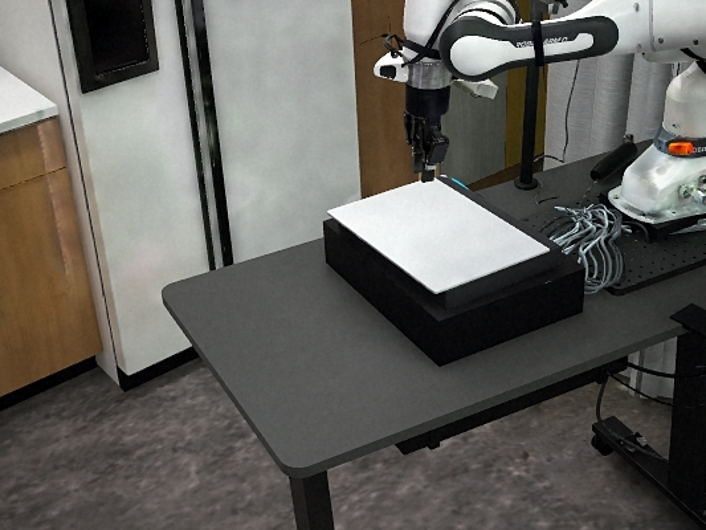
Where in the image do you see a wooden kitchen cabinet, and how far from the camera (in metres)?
[24,268], 3.029 metres

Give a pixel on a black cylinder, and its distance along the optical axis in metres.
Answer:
[624,150], 2.470 metres

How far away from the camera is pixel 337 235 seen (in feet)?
6.938

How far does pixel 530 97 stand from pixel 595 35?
63.1 centimetres

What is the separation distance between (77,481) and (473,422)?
1.392 m

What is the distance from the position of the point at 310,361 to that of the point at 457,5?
0.630 meters

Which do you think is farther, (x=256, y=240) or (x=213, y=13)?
(x=256, y=240)

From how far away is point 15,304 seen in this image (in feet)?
10.024

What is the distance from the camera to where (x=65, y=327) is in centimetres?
318.8

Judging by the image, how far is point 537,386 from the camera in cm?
187.1

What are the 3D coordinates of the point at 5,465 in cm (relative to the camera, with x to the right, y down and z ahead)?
(-93.5, 54.1, 306.4)

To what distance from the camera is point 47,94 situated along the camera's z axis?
293.2 cm

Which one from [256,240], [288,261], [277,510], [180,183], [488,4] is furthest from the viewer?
[256,240]

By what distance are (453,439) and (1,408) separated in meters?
1.291

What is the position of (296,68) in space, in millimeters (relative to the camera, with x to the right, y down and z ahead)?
(-157, -541, 3145)

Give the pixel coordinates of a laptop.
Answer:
(448, 237)

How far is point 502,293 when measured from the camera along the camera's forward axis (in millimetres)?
1916

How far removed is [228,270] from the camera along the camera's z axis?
2.197 m

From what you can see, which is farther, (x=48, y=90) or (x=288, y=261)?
(x=48, y=90)

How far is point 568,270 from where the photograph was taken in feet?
6.452

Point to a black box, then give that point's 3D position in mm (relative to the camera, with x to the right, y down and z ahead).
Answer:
(408, 316), at (94, 87, 1947)
